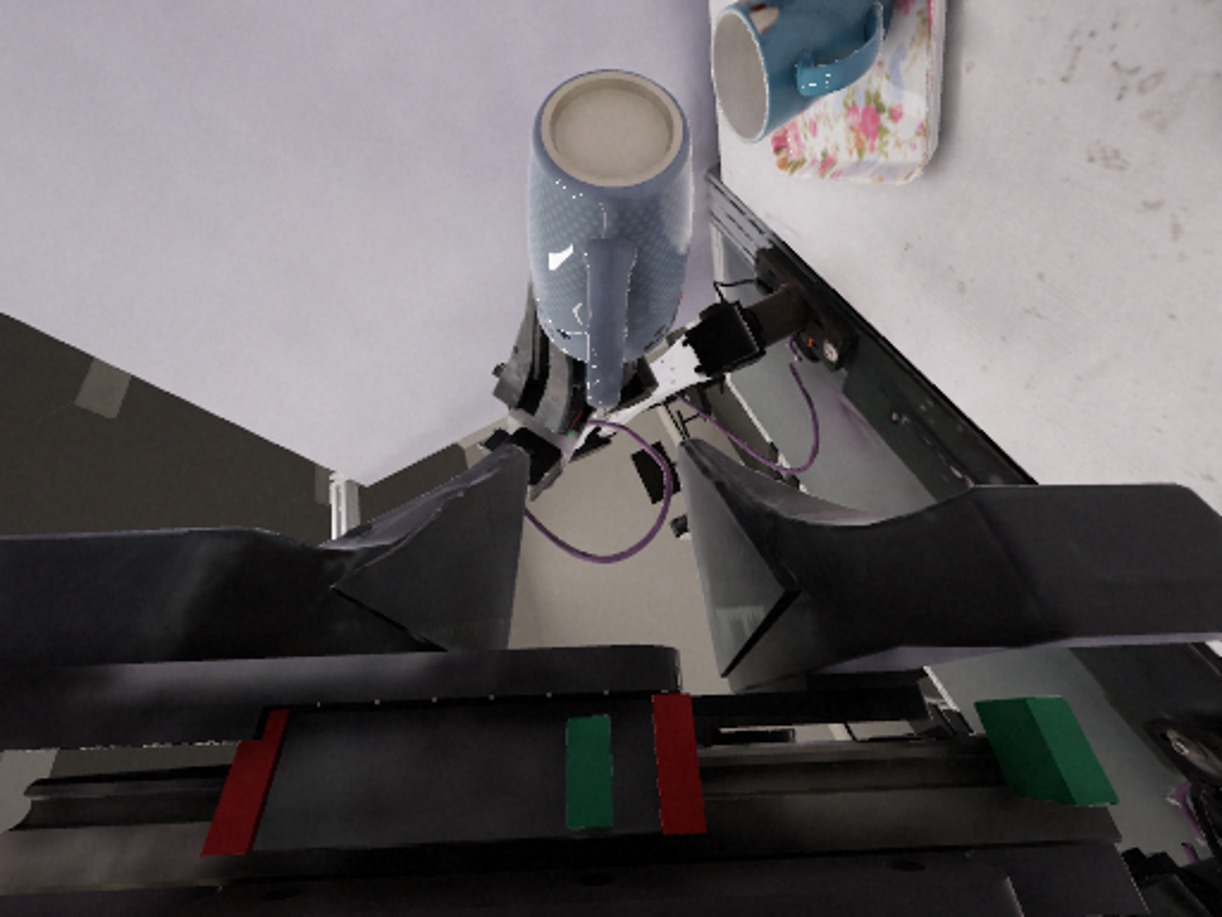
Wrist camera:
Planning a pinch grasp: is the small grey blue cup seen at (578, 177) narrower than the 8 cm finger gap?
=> Yep.
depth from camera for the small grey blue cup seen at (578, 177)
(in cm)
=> 12.1
